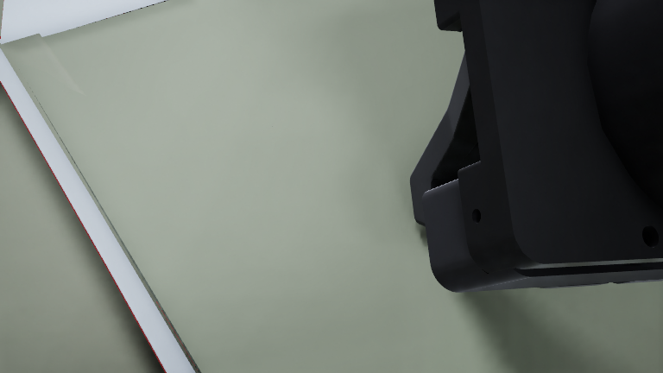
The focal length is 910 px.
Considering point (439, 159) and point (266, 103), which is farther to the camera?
point (266, 103)

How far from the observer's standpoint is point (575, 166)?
15.9 centimetres

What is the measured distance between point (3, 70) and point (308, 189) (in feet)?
0.336

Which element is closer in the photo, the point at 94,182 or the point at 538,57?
the point at 538,57

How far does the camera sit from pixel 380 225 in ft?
0.867

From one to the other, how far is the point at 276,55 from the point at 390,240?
0.085 metres

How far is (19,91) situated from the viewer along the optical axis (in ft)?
0.920

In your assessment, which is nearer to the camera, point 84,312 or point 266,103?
point 84,312

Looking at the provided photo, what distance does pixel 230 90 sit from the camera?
0.296 metres

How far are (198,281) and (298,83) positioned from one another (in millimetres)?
87

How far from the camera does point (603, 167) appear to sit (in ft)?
0.532

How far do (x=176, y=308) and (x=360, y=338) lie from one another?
4.8cm

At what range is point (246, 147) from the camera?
0.280m

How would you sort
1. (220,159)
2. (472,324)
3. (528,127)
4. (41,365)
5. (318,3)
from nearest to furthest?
(528,127) → (41,365) → (472,324) → (220,159) → (318,3)

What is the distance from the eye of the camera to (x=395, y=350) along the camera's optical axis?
0.236 metres

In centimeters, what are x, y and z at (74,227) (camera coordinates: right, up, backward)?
(-7.1, -1.1, -25.3)

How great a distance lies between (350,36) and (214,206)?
0.091 m

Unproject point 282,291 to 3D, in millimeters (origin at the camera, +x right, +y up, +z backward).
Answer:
(-13, -28, -244)

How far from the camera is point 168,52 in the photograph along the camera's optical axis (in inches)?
12.03

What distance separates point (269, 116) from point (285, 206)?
1.49 inches

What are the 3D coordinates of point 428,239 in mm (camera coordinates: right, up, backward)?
(18, -10, -174)

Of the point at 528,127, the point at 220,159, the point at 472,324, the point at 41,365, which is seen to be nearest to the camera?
the point at 528,127

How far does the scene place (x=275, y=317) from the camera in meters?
0.238
